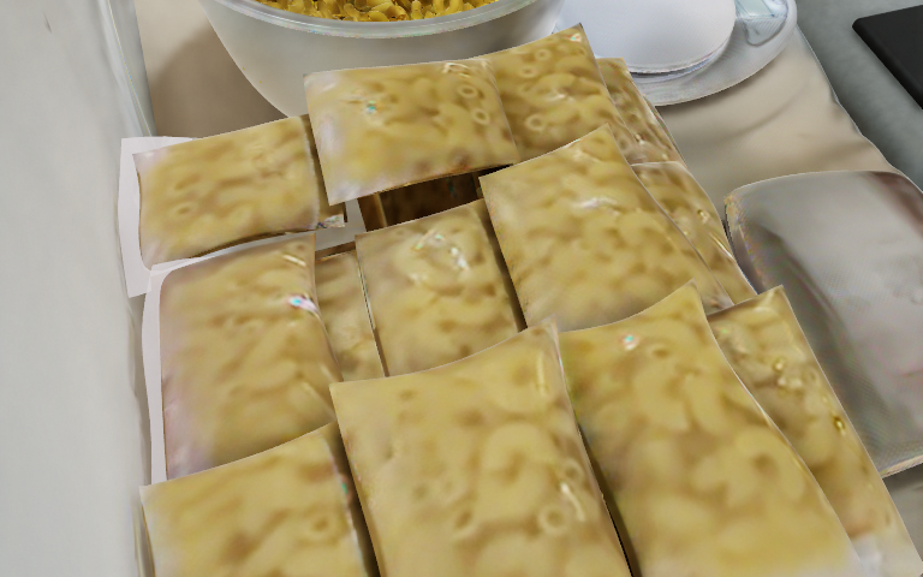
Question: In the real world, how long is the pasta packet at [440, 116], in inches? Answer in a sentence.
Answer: From one end to the other, the pasta packet at [440, 116] is roughly 2.5 inches.

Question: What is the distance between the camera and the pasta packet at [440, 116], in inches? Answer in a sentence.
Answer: The distance between the lens and the pasta packet at [440, 116] is 9.8 inches.

